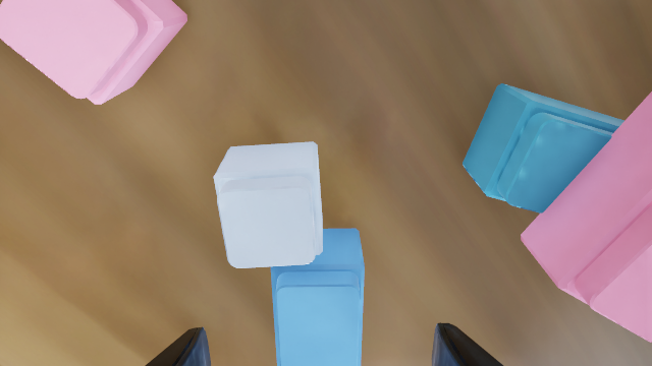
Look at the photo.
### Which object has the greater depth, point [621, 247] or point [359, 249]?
Point [359, 249].

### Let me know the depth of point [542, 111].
8.1 centimetres.

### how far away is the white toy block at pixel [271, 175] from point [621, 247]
5.9 centimetres.

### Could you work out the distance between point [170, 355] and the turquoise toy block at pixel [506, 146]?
7.4 centimetres.

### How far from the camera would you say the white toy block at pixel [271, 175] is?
8.5 centimetres.

